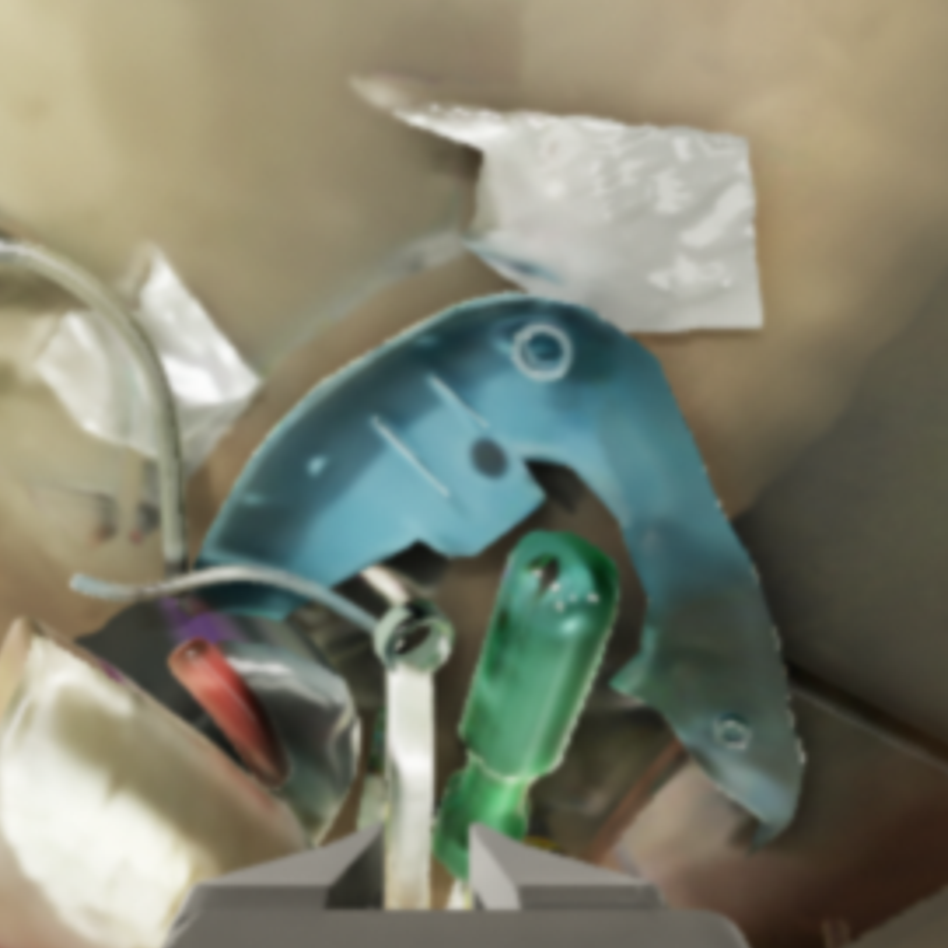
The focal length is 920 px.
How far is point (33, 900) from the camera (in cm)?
17.8
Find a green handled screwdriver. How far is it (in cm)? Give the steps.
Location: (505, 732)
Edge pixels: (466, 707), (569, 738)
Size in pixels = sqrt((569 - 466)**2 + (738 - 707)**2) = 108 px
Real size ~ 2.5 cm
Depth = focal length * real size / size in pixels = 920 * 2.5 / 108 = 21.3 cm
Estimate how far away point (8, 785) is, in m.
0.175
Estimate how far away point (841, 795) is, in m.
0.221
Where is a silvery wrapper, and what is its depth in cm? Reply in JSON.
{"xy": [603, 243], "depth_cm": 18.3}
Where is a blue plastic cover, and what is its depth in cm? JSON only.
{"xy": [547, 390], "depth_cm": 20.3}
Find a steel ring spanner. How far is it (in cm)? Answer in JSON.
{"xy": [407, 753], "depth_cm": 22.4}
